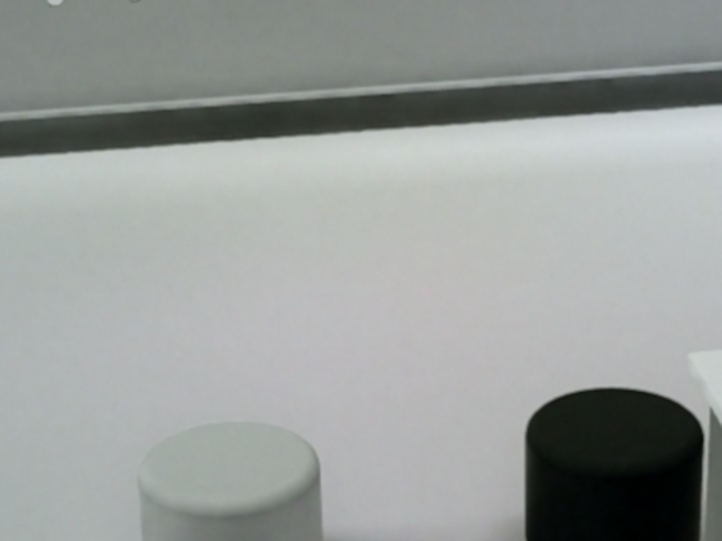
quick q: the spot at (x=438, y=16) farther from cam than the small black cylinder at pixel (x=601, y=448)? Yes.
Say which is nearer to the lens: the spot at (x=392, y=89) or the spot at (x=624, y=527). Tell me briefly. The spot at (x=624, y=527) is in front.
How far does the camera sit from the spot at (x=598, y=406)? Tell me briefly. Somewhere near 494 mm.
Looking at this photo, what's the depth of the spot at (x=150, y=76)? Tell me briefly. 735 mm or so.
